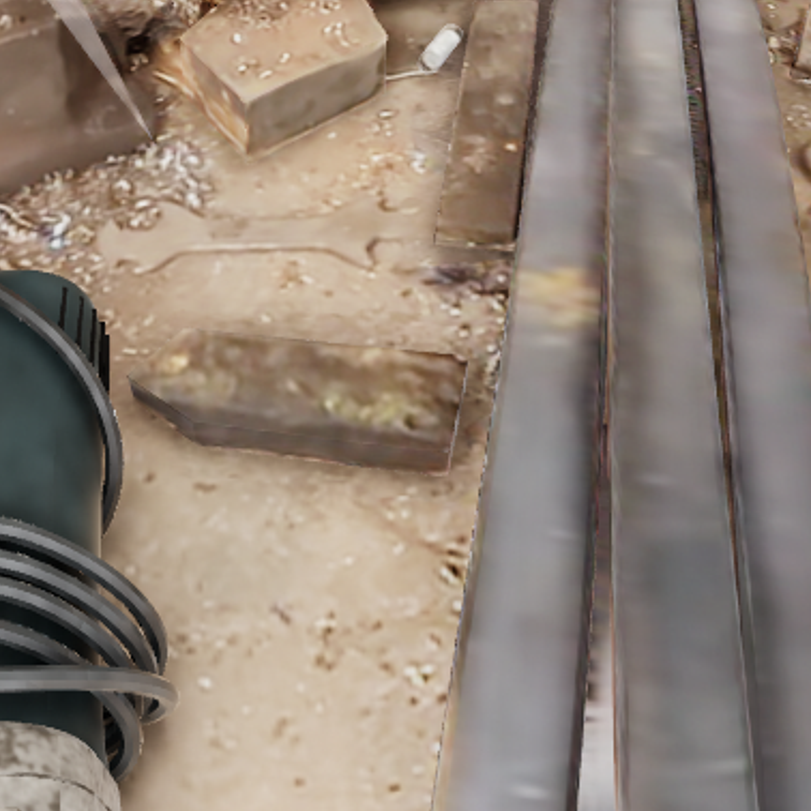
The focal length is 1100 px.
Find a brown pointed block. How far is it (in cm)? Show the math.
Location: (207, 402)
Edges: (129, 383), (458, 416)
Size in the image = sqrt((458 - 129)**2 + (416 - 383)**2) = 331 px
Real size ~ 12.0 cm
Depth = focal length * real size / size in the image = 1100 * 12.0 / 331 = 39.9 cm
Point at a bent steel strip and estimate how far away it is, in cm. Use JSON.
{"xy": [771, 402], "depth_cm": 26.6}
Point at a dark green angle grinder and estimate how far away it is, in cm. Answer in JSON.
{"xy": [3, 558], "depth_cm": 25.5}
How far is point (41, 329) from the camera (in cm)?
31.5
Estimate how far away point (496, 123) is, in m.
0.518
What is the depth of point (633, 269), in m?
0.295
